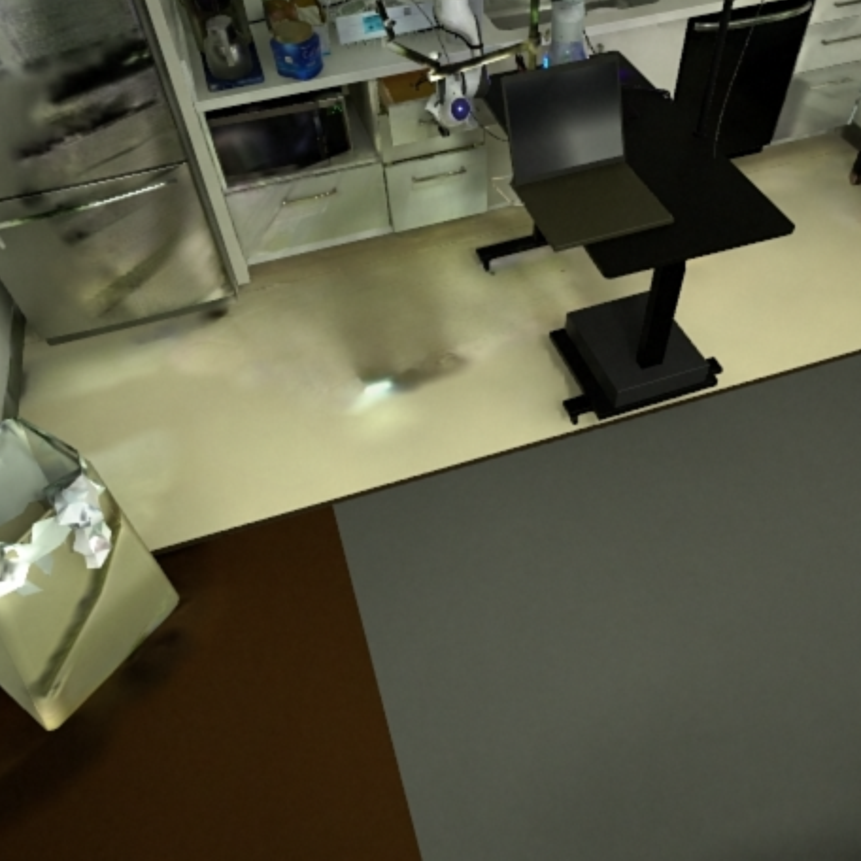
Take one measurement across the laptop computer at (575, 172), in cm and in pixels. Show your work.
Real span ≈ 55.1 cm
Edge pixels: (549, 66), (593, 243)
Span in pixels = √((593 - 549)² + (243 - 66)²) = 182 px
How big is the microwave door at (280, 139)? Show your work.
Real span ≈ 44.3 cm
Edge pixels: (215, 151), (324, 132)
Span in pixels = √((324 - 215)² + (151 - 132)²) = 111 px
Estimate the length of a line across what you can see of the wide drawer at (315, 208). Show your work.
Real span ≈ 66.6 cm
Edge pixels: (234, 226), (385, 193)
Span in pixels = √((385 - 234)² + (226 - 193)²) = 155 px
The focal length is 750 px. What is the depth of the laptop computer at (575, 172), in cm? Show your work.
Distance from the camera = focal length · real span / span in pixels = 750 · 55.1 / 182 = 227.1 cm
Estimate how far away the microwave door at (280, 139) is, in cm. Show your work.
Distance from the camera = focal length · real span / span in pixels = 750 · 44.3 / 111 = 299.3 cm
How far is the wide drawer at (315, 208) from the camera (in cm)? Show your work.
Distance from the camera = focal length · real span / span in pixels = 750 · 66.6 / 155 = 322.3 cm
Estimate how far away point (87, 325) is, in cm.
304.9
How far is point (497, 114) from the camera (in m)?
2.635
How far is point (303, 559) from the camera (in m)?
2.475
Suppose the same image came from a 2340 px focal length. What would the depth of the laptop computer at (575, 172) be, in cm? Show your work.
Distance from the camera = focal length · real span / span in pixels = 2340 · 55.1 / 182 = 708.4 cm
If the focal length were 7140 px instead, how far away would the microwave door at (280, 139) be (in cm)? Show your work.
Distance from the camera = focal length · real span / span in pixels = 7140 · 44.3 / 111 = 2849.6 cm
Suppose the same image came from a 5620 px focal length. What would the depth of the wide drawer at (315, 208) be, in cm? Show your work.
Distance from the camera = focal length · real span / span in pixels = 5620 · 66.6 / 155 = 2414.8 cm
